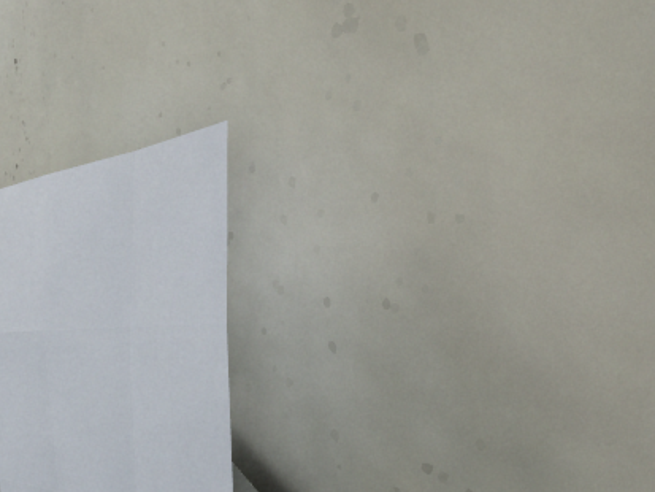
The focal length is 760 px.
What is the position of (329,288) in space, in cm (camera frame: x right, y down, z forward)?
(0.0, 1.0, 18.0)

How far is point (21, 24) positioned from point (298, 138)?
14.0cm

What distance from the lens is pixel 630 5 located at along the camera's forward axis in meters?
0.129

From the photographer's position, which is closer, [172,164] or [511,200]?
[511,200]

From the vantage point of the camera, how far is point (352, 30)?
0.168 m

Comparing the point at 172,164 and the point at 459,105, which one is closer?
the point at 459,105

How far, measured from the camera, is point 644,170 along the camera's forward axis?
130 mm

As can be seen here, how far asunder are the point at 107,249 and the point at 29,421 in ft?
0.192

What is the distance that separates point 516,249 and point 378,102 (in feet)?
0.146

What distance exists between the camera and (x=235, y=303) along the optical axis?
20.3 cm

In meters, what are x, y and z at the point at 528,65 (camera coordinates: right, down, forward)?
(0.037, -0.033, 0.142)

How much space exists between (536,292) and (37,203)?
136mm

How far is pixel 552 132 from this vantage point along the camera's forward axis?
140 millimetres

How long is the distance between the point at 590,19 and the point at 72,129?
0.570 feet

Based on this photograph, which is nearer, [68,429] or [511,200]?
[511,200]

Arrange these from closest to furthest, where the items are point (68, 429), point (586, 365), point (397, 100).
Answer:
point (586, 365) → point (397, 100) → point (68, 429)

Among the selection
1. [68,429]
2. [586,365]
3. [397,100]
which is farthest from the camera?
[68,429]

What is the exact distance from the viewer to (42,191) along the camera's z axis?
20.6cm

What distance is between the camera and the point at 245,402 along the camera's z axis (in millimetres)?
205

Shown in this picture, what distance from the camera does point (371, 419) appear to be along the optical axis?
0.576 feet

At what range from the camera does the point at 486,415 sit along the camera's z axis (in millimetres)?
155

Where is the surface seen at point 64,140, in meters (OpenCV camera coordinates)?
(-0.089, -0.035, 0.253)

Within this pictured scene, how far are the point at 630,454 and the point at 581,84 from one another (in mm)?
66
